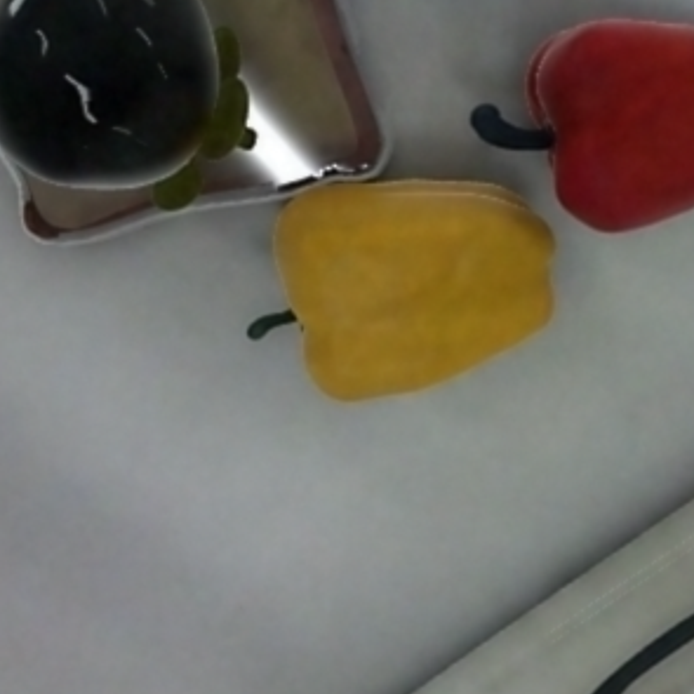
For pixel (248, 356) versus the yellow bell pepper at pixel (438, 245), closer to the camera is the yellow bell pepper at pixel (438, 245).
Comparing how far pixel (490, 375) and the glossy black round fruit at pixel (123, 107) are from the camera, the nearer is the glossy black round fruit at pixel (123, 107).
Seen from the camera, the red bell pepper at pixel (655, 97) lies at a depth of 18.9 cm.
